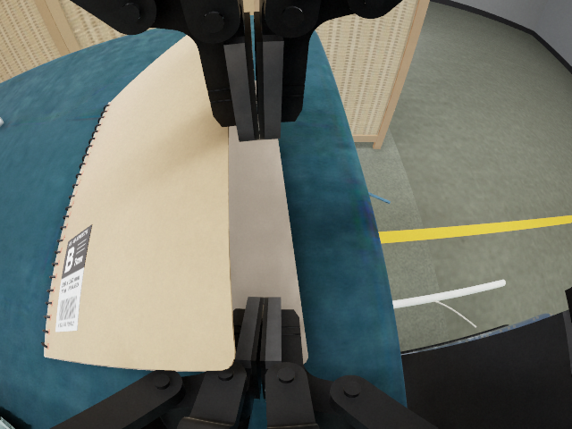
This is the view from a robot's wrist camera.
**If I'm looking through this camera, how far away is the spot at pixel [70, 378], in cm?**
11.4

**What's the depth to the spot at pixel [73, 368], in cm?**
11.7

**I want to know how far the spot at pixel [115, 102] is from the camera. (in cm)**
19.9

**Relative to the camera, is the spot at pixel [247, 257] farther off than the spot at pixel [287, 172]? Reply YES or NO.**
NO.

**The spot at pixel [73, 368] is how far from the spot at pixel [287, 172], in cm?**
18.0

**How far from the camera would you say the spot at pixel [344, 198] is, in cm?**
17.4

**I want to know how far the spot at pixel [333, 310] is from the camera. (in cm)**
14.1

